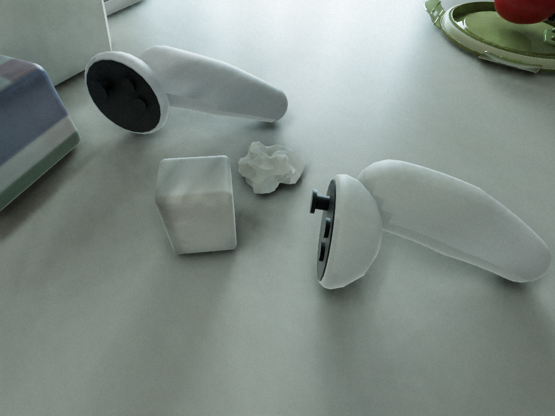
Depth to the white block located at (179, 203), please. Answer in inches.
5.7 inches.
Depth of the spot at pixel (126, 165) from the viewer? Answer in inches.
8.7 inches.
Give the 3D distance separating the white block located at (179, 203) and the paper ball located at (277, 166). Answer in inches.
3.0 inches.
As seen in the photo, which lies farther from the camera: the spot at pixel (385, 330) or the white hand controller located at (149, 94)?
The white hand controller located at (149, 94).
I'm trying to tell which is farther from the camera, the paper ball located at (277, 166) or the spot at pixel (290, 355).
The paper ball located at (277, 166).
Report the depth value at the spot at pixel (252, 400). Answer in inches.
5.4 inches.
